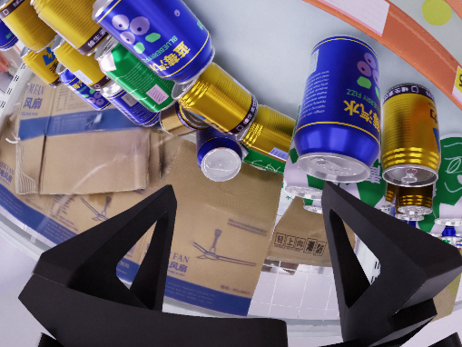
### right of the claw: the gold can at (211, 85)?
No

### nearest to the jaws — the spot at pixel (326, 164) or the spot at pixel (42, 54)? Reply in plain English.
Of the spot at pixel (326, 164) and the spot at pixel (42, 54), the manipulator's fingertips sit nearer to the spot at pixel (326, 164).

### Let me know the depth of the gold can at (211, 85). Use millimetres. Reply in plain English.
From where the picture was taken, the gold can at (211, 85) is about 230 millimeters away.

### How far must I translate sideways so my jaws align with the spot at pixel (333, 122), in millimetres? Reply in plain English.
Measured sideways from the fingers, the position of the spot at pixel (333, 122) is 53 millimeters to the right.

